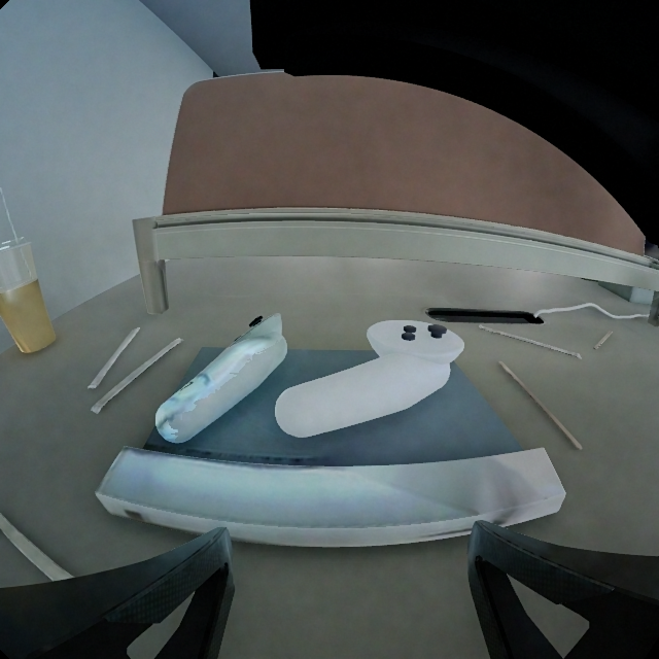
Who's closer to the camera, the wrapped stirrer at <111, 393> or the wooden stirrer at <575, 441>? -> The wooden stirrer
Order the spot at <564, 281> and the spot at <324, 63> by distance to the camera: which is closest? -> The spot at <324, 63>
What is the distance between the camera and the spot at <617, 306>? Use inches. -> 21.5 inches
